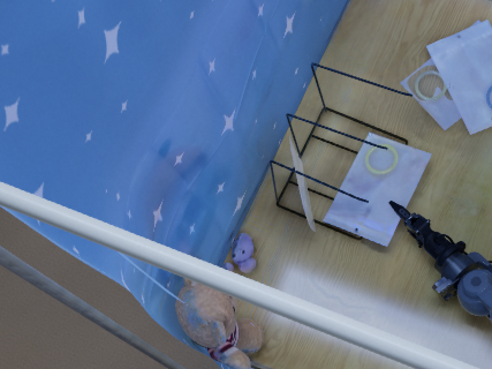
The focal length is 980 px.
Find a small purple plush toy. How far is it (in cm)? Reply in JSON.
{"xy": [248, 265], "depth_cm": 216.2}
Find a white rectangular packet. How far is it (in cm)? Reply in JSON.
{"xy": [372, 183], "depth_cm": 217.4}
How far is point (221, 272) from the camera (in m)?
0.919
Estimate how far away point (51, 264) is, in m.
2.994
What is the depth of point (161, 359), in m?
2.147
